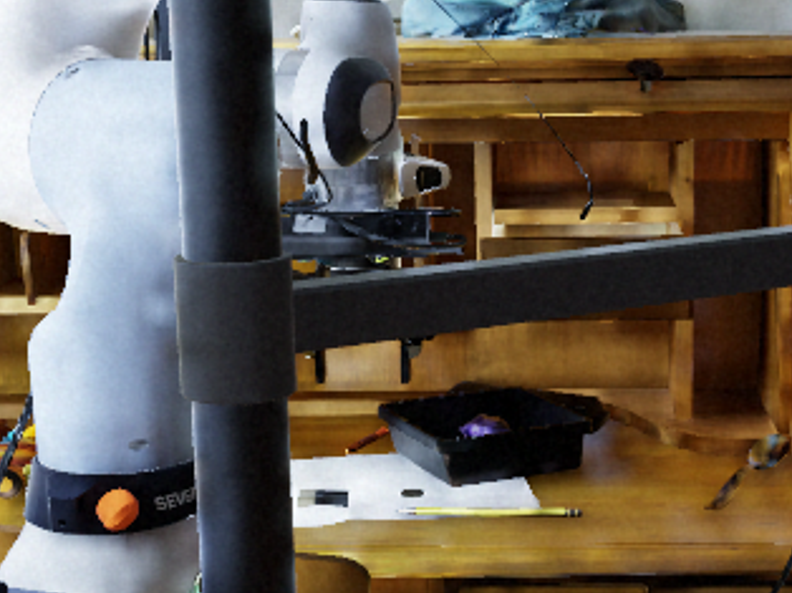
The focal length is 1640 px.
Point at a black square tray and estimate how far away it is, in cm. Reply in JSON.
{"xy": [419, 440], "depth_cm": 162.6}
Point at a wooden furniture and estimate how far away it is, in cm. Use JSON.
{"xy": [586, 99], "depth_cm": 165.1}
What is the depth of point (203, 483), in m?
0.60
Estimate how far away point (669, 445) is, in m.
1.76
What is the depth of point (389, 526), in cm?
151.5
